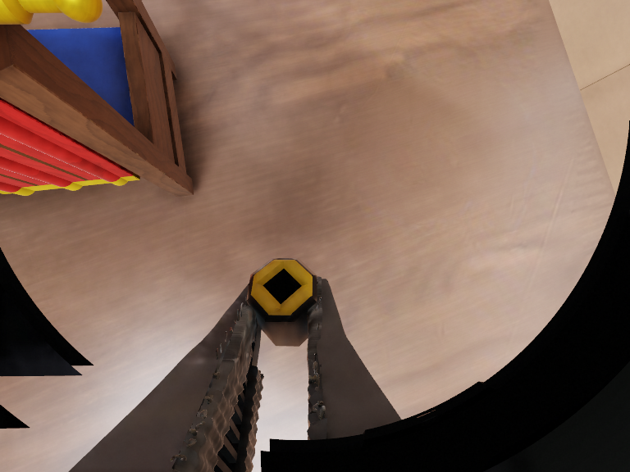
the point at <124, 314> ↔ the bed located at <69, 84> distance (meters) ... 0.157
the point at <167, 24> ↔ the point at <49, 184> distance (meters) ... 0.145
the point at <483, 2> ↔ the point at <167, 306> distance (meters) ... 0.360
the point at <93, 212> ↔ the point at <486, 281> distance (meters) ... 0.300
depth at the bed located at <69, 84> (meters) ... 0.076
